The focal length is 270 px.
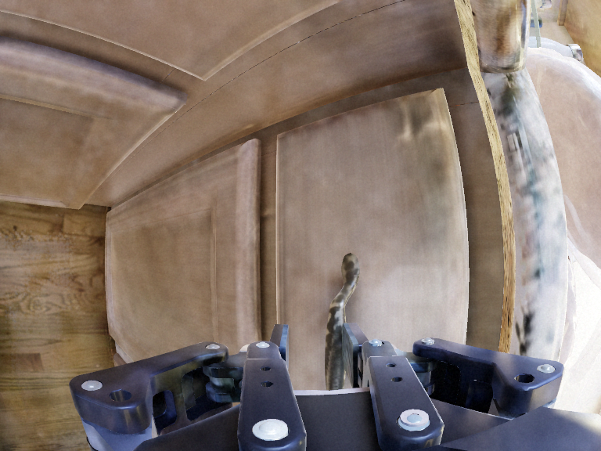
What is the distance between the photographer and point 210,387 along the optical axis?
82 millimetres

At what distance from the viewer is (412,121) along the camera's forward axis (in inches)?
5.61

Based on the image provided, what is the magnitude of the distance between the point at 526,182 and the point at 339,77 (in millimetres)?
136

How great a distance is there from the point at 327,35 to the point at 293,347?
0.205m

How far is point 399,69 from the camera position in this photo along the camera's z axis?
0.495 feet

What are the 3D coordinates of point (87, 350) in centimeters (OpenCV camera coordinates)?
(-63.9, 37.4, 55.4)

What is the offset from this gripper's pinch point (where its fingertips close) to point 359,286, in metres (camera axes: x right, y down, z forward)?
(0.028, -0.025, 0.020)

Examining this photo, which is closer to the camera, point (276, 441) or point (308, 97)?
point (276, 441)

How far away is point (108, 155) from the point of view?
22.0 cm

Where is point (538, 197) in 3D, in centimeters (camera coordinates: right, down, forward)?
(10.7, -1.2, 8.5)

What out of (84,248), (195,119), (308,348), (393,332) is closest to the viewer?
(393,332)

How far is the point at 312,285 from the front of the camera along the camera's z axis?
0.175 m

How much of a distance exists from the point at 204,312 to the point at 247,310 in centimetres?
7.2

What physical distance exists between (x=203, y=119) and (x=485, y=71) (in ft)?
0.728

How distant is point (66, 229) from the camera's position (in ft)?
1.828

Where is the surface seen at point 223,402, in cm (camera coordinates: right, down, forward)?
(-2.8, 6.4, 7.8)

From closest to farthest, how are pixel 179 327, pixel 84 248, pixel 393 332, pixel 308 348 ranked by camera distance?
pixel 393 332 < pixel 308 348 < pixel 179 327 < pixel 84 248

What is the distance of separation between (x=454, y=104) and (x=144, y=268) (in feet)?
1.450

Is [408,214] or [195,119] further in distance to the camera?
[195,119]

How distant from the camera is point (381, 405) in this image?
0.043 metres

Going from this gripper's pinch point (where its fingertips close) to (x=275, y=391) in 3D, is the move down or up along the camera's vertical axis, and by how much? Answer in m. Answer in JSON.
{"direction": "up", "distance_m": 0.026}

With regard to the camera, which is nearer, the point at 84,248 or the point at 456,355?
the point at 456,355

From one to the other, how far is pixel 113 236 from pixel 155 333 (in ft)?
1.028

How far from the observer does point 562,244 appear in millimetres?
78

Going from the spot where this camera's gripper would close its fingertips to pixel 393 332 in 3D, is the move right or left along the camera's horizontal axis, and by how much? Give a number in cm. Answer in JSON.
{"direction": "right", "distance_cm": 4.6}

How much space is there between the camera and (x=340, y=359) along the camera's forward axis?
0.134 metres

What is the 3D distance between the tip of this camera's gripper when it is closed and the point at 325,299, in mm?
37
